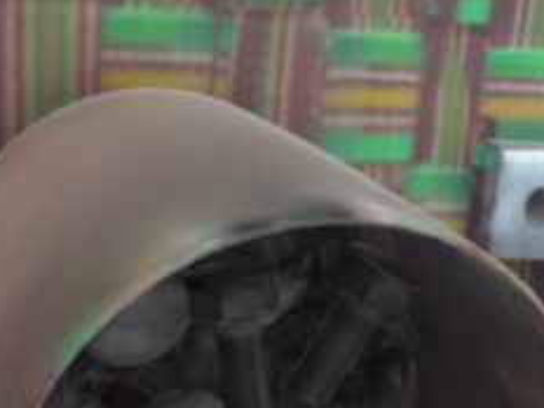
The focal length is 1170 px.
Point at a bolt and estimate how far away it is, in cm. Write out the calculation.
Location: (359, 270)
Edge pixels: (300, 400), (391, 257)
Apparent size = √((391 − 300)² + (400 − 257)²) = 169 px
Real size ≈ 3.8 cm
Depth = focal length × real size ÷ apparent size = 1170 × 3.8 ÷ 169 = 26.3 cm
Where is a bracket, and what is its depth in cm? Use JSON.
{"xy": [502, 212], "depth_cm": 32.7}
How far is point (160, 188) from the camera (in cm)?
20.5
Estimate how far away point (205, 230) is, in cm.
18.2
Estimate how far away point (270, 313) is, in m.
0.247
